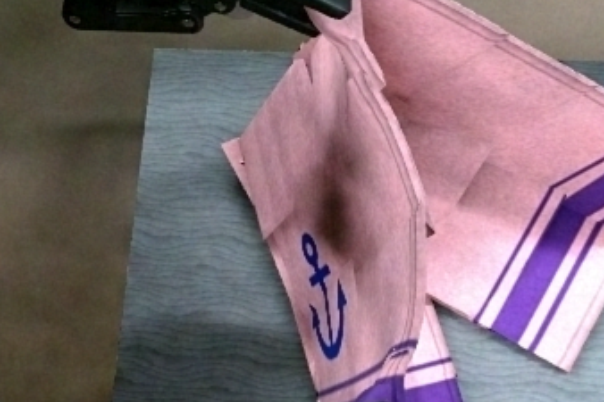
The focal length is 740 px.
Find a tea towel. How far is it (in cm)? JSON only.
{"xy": [360, 224], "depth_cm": 35.7}
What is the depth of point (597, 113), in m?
0.402
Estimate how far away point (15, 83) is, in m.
0.647
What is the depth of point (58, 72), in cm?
64.7
